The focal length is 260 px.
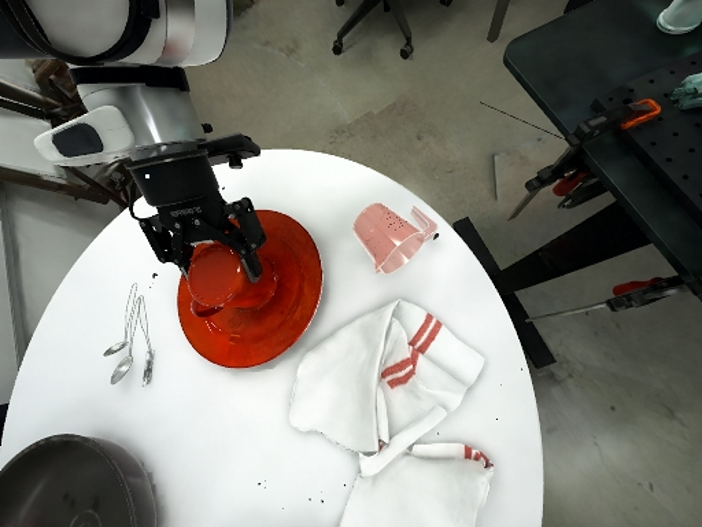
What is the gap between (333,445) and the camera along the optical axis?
0.36 m

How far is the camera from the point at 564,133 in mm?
349

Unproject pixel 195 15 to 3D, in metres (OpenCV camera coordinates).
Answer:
(-0.108, -0.172, 0.178)

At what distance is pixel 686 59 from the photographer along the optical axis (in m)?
0.32

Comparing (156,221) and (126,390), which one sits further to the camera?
(126,390)

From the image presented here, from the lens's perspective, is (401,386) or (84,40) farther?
(401,386)

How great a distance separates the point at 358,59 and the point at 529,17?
91.3cm

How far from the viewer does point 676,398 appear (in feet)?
2.79

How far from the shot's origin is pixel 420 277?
0.39m

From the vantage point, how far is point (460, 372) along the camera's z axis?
0.34 meters

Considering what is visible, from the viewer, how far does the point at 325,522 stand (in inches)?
13.29

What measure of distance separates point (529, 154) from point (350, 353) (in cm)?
129.1

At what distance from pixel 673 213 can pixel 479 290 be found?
0.22m

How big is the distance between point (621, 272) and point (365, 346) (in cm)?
118.4

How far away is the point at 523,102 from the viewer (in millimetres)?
1225

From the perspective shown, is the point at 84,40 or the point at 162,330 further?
the point at 162,330

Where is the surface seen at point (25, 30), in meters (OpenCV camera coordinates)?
(-0.163, -0.116, 0.128)
